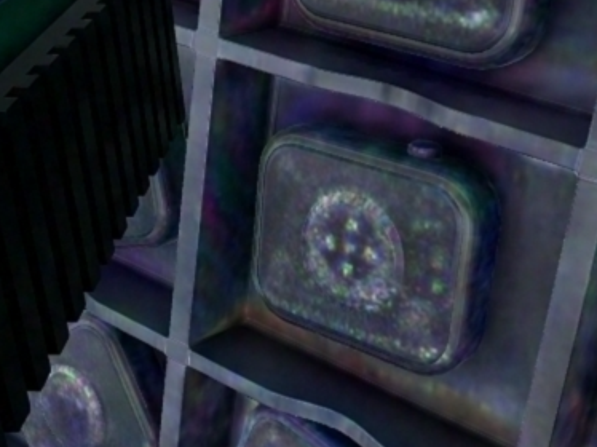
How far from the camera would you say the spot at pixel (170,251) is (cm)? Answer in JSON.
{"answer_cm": 21.9}
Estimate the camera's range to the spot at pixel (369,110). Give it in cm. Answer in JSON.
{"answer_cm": 17.8}
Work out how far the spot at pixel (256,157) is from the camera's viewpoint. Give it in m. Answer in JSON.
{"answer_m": 0.194}
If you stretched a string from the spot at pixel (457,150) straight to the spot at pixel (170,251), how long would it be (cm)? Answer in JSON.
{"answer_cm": 7.8}
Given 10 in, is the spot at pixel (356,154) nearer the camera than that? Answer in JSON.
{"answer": true}
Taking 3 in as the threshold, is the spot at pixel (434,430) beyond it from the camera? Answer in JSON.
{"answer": true}
